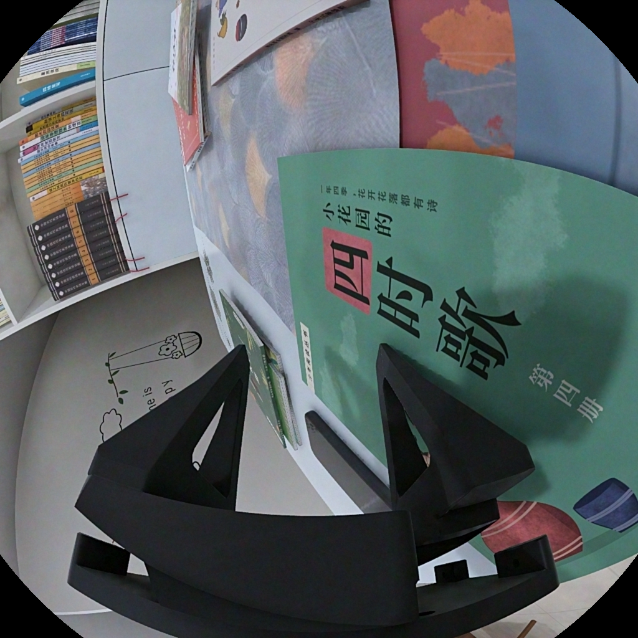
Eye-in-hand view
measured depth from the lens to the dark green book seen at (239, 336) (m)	0.394
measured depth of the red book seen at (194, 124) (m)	0.259
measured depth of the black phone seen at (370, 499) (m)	0.193
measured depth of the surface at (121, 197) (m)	0.470
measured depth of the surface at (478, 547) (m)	0.093
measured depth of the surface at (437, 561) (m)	0.149
